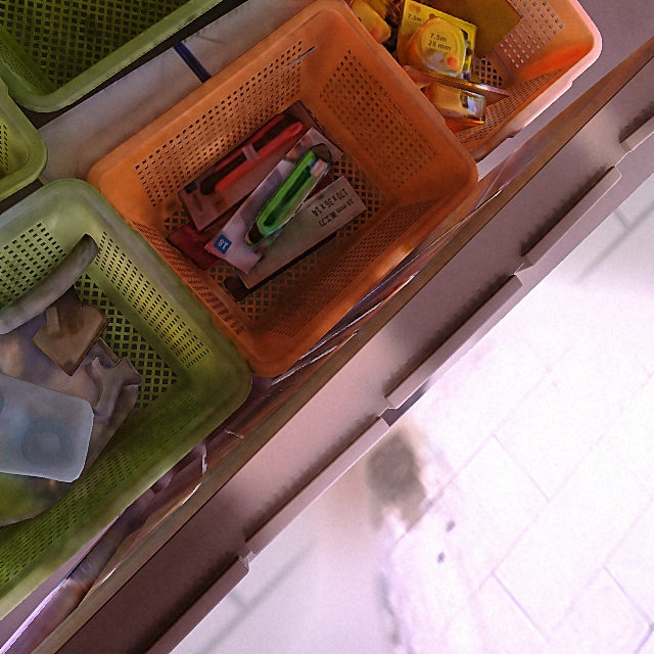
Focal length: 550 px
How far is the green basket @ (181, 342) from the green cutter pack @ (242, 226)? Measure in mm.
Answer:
~169 mm.
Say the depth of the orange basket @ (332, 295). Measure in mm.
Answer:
~638 mm.
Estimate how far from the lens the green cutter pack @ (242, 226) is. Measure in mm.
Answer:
~692 mm.
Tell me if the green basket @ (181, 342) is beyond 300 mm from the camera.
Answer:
Yes.
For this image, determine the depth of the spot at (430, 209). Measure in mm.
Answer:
~660 mm.
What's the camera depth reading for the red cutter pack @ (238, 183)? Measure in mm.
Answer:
~698 mm.
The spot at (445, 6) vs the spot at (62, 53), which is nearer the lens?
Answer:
The spot at (62, 53).
